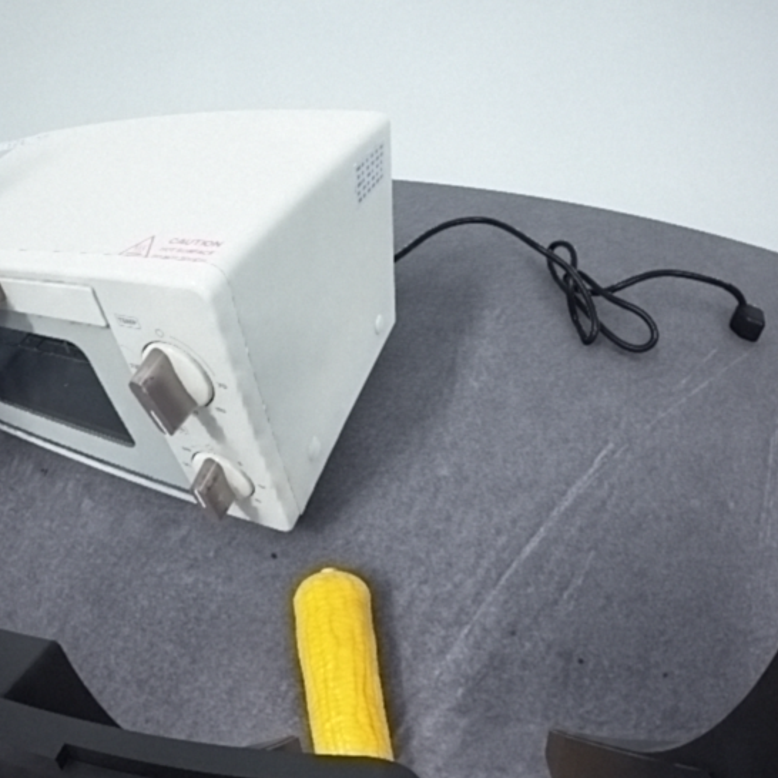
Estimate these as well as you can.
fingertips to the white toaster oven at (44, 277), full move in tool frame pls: 16.6 centimetres to the left, 14.2 centimetres up, 9.9 centimetres forward
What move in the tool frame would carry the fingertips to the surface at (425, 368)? 1.0 centimetres to the right, 5.8 centimetres up, 32.4 centimetres forward
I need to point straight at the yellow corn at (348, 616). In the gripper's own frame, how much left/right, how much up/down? 3.6 centimetres to the left, 3.6 centimetres down
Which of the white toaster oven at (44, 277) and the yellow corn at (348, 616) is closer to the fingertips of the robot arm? the yellow corn
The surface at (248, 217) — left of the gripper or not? yes
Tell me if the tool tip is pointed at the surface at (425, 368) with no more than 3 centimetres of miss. no
